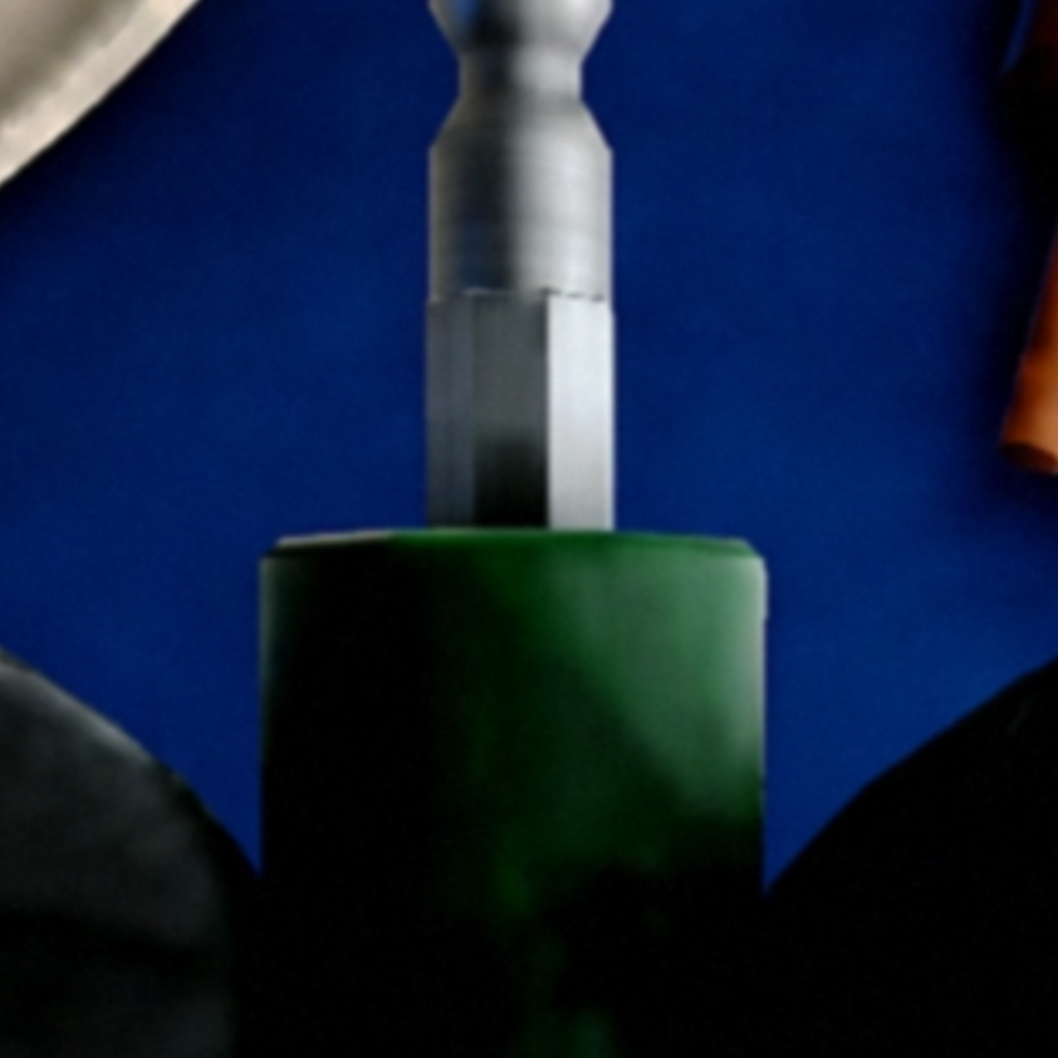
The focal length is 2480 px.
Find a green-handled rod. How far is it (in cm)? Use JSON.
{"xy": [596, 728], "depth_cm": 8.8}
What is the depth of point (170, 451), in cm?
18.4
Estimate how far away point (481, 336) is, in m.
0.093
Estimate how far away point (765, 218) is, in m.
0.197
